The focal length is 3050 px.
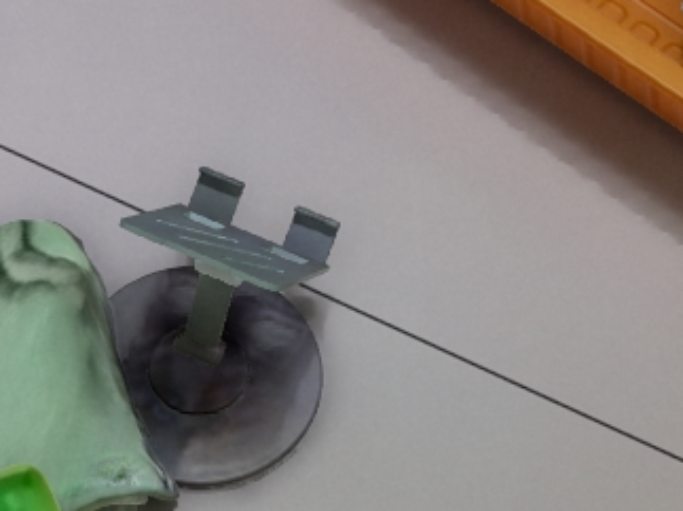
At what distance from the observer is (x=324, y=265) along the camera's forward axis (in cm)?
99.5

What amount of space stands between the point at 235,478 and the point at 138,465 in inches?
1.43

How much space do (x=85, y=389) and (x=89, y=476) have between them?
0.030 m

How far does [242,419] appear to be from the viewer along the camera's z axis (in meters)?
1.001

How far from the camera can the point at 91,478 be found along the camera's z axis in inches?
37.90

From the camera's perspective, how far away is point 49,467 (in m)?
0.966

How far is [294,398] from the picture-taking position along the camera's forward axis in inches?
39.61

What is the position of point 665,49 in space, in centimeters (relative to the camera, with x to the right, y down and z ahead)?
(11.5, -7.3, 108.9)

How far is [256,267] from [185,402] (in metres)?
0.074

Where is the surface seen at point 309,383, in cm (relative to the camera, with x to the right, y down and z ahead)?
(-1.1, 4.2, 100.9)

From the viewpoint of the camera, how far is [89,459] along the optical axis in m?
0.965

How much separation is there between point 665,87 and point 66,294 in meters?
0.208

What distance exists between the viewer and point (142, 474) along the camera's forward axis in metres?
0.969

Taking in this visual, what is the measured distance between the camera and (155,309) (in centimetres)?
102.0
